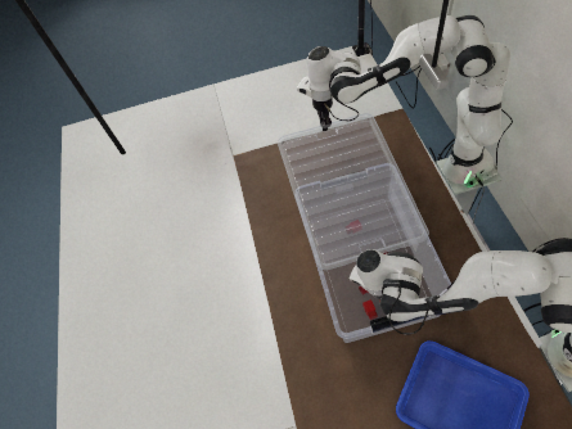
Depth estimate for the surface at x=248, y=293, please. 1.6 meters
When you look at this photo, can you tell me which of the two, the surface at x=193, y=122 or the blue tray seen at x=474, y=406, is positioned farther away from the camera that took it? The surface at x=193, y=122
Which sits further from the lens, the surface at x=176, y=180 or the surface at x=293, y=394? The surface at x=176, y=180
